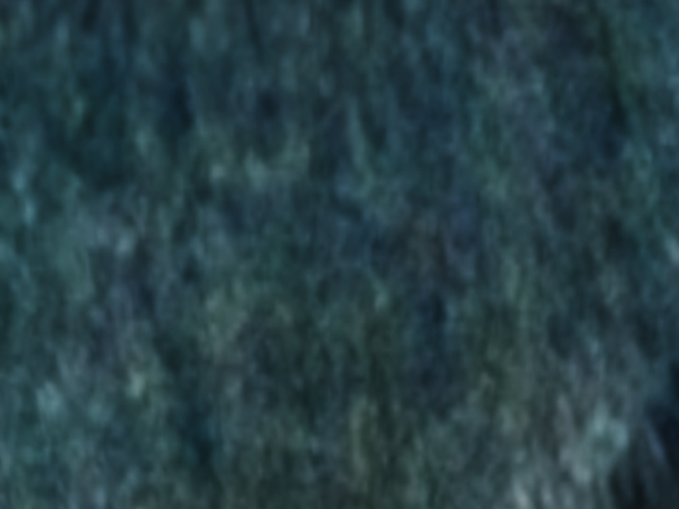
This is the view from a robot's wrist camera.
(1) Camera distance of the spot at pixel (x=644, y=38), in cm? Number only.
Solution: 8.6
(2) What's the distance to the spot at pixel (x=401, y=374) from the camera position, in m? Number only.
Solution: 0.085
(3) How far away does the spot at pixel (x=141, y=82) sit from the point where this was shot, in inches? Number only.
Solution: 3.3
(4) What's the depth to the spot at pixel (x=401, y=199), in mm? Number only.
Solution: 85
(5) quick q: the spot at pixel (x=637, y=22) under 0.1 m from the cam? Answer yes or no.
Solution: yes
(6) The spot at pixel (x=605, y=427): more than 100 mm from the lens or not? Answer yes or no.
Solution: no
